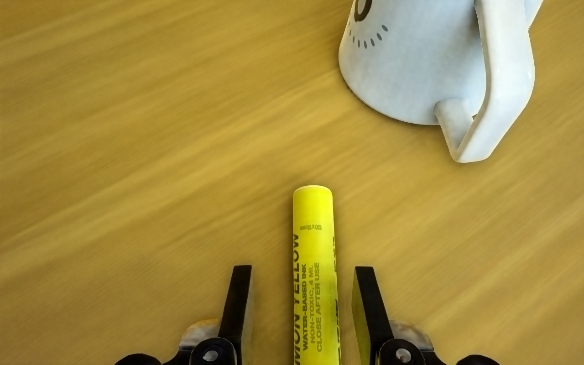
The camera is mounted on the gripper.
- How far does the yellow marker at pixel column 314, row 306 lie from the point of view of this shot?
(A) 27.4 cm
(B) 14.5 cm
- (B) 14.5 cm
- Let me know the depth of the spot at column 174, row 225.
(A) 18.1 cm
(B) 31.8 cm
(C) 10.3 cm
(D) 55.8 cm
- (A) 18.1 cm
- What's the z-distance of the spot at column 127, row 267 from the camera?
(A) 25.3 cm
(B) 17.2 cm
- (B) 17.2 cm
